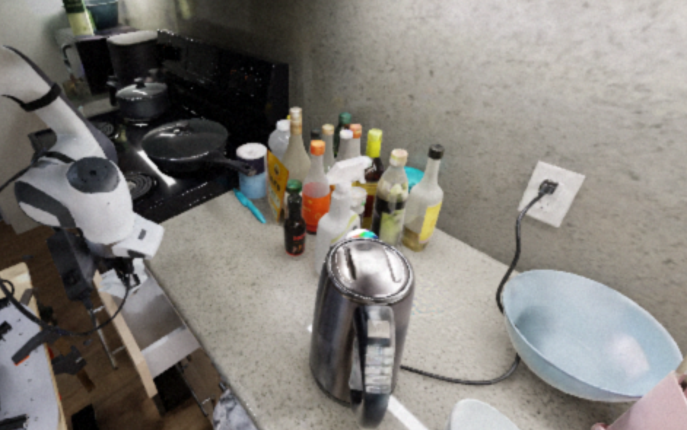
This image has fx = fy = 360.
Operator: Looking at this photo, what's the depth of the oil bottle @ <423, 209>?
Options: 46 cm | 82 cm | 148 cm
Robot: 82 cm
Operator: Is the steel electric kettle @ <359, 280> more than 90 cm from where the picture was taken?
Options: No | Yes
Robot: No
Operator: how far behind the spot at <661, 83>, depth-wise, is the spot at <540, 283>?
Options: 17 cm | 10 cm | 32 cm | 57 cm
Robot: 17 cm
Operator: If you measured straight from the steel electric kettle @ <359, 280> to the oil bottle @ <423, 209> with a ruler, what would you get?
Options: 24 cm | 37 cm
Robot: 37 cm
